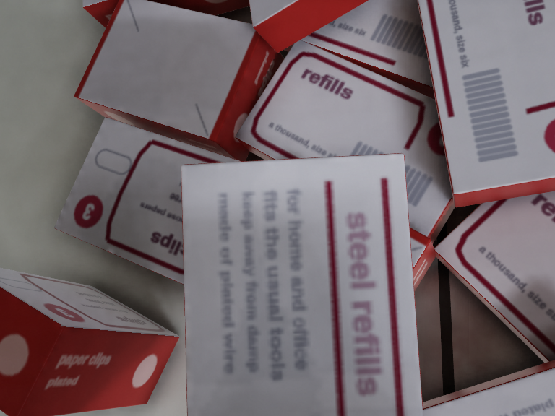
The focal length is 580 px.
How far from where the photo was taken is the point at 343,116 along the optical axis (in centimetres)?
16.6

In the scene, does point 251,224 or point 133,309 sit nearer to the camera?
point 251,224

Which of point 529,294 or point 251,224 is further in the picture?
point 529,294

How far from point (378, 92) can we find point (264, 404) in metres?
0.10

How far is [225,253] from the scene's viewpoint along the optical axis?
0.302 feet

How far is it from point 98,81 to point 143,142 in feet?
0.09

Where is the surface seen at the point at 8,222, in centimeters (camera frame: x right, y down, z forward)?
(-9.7, 0.5, 21.2)

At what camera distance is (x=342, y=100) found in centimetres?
16.7

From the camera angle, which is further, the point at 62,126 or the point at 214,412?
the point at 62,126

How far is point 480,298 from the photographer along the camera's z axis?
0.15 meters

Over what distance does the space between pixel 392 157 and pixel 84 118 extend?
0.15m

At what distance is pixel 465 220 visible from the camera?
0.15m

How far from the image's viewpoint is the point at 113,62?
0.607ft

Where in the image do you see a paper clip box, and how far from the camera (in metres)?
[122, 357], 0.155 metres

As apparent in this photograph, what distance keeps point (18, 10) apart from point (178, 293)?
0.14 m

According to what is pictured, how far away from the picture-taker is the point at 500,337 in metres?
0.15

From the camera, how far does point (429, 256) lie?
151 mm

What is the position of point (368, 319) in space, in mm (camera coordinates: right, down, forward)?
(14, 17, 90)
